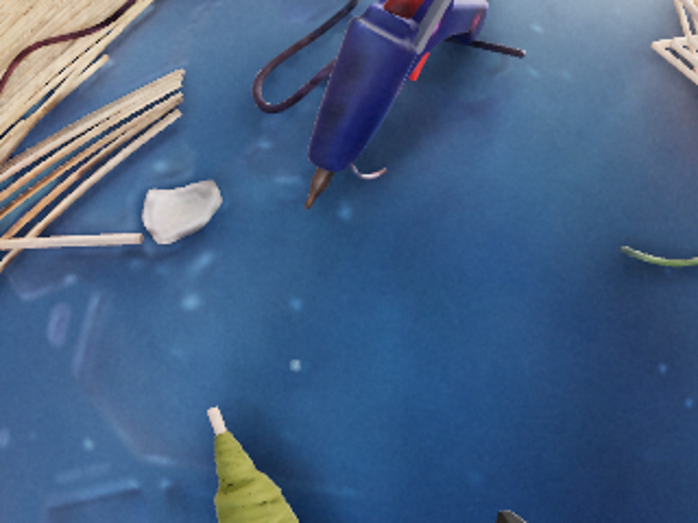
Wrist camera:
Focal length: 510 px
[request] From the camera, how far is the hot glue gun located at x=432, y=1?
[A] 172 millimeters
[B] 82 millimeters
[reply] [A]
[request] Given the surface at x=107, y=120 and the surface at x=236, y=447, return the one closer to the camera.
[A] the surface at x=107, y=120
[B] the surface at x=236, y=447
[reply] [B]
[request] dist the surface at x=598, y=64 to the surface at x=190, y=38?
[A] 75 millimeters
[B] 129 millimeters
[C] 386 millimeters
[D] 223 millimeters
[reply] [D]
